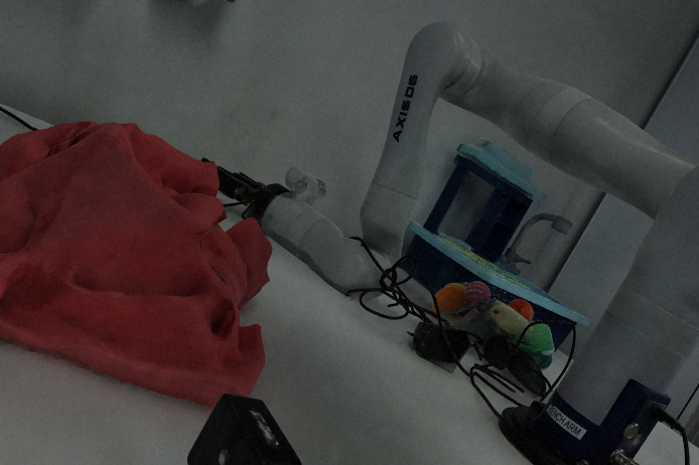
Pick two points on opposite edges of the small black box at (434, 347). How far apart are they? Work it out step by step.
Physical size: about 3.7 cm
Edge pixels: (418, 355), (445, 343)
Apparent size = sqrt((445 - 418)^2 + (355 - 343)^2) = 30 px
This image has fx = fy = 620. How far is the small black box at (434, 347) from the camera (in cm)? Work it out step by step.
Depth = focal length * physical size / apparent size = 620 * 3.7 / 30 = 76.5 cm
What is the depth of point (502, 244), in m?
1.479
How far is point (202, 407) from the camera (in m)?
0.378
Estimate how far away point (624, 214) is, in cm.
158.1
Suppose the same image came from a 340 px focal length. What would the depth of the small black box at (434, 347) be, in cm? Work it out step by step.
Depth = focal length * physical size / apparent size = 340 * 3.7 / 30 = 41.9 cm
